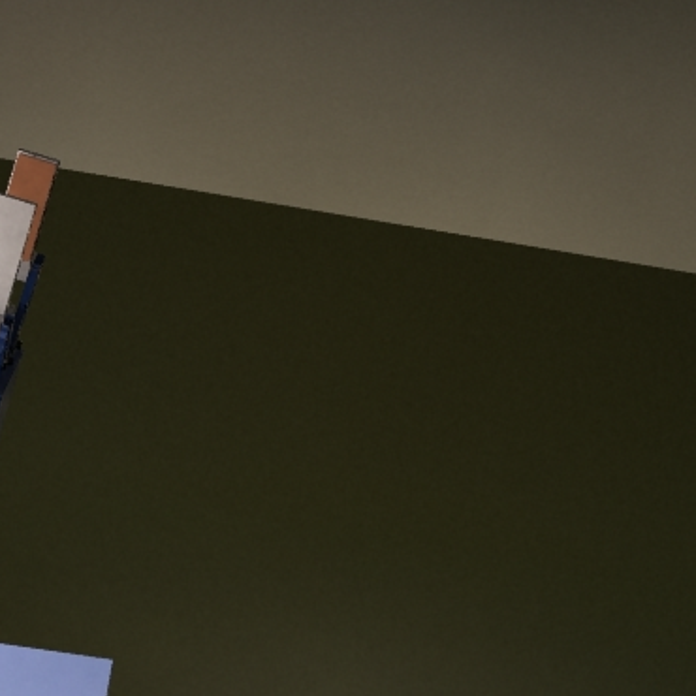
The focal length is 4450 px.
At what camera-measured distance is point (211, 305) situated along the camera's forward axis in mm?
4142

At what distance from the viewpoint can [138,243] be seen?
165.28 inches

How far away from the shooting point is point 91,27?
13.647 feet

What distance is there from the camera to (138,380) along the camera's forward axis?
4049 mm

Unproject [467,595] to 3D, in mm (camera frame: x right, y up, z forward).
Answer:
(104, -216, 3886)

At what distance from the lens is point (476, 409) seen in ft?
13.37

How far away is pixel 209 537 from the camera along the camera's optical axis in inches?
153.65

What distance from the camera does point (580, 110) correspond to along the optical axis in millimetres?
4157

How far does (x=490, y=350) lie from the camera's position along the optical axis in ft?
13.59

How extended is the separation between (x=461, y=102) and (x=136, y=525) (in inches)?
21.72

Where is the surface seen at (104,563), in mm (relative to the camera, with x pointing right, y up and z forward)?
(-211, -187, 3861)

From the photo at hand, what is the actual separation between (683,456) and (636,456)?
0.04 meters

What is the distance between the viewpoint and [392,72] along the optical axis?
163.53 inches

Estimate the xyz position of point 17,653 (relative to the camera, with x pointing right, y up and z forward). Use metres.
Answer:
(-0.201, -0.186, 2.707)

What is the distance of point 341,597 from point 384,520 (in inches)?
4.35

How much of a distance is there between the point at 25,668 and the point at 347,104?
1557mm

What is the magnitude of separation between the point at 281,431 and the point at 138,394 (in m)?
0.14
